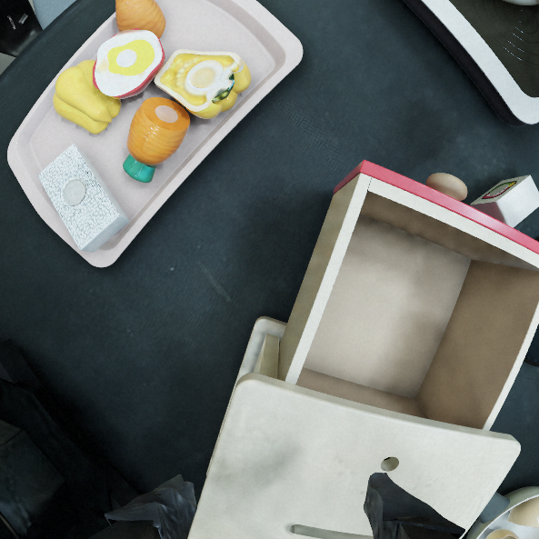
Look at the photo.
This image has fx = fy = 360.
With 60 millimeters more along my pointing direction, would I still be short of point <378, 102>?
yes
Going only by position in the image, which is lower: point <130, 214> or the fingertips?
the fingertips
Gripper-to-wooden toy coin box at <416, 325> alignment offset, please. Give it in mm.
86 millimeters to the right, 20 millimeters up
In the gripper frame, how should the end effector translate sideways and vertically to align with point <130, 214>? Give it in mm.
112 millimeters to the left, 97 millimeters up
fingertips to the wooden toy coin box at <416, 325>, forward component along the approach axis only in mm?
about 132 millimeters
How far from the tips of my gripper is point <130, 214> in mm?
about 204 millimeters
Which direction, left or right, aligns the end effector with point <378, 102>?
right
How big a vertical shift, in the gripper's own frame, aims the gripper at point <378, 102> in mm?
176 millimeters up
